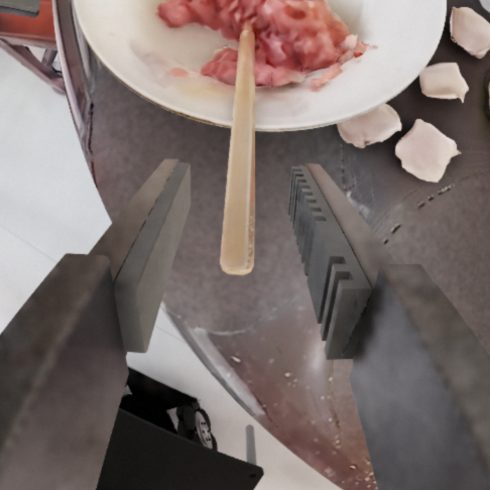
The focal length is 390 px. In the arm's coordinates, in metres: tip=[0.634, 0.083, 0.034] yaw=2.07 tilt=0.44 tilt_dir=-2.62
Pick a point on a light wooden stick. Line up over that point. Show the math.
Light wooden stick: at (241, 182)
Going straight down, the gripper lands at: (240, 193)
Offset right in the picture: about 0.000 m
Offset up in the picture: about 0.004 m
Picture right, in the arm's axes = (cos(yaw), sin(yaw)) = (cos(2.07), sin(2.07)) = (-0.479, 0.878)
Picture up, in the arm's axes = (-sin(yaw), cos(yaw)) = (-0.878, -0.479)
Move = offset right * picture right + offset up * picture up = 0.000 * (-0.479, 0.878) + 0.004 * (-0.878, -0.479) = (-0.004, -0.002) m
Goal = tip + move = (0.634, 0.083) + (-0.004, -0.002) = (0.630, 0.081) m
Distance to move = sqrt((-0.004)^2 + (-0.002)^2) = 0.004 m
Lined up before the move (within 0.02 m)? 0.004 < 0.02, so yes
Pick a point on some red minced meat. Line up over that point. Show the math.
Red minced meat: at (291, 19)
Going straight down, the gripper lands at: (240, 193)
Offset right in the picture: about 0.021 m
Offset up in the picture: about 0.089 m
Picture right, in the arm's axes = (cos(yaw), sin(yaw)) = (cos(2.07), sin(2.07)) = (-0.479, 0.878)
Picture up, in the arm's axes = (-sin(yaw), cos(yaw)) = (-0.878, -0.479)
Move = offset right * picture right + offset up * picture up = 0.021 * (-0.479, 0.878) + 0.089 * (-0.878, -0.479) = (-0.088, -0.024) m
Goal = tip + move = (0.634, 0.083) + (-0.088, -0.024) = (0.546, 0.059) m
Distance to move = sqrt((-0.088)^2 + (-0.024)^2) = 0.091 m
Lined up before the move (within 0.02 m)? 0.091 >= 0.02, so no
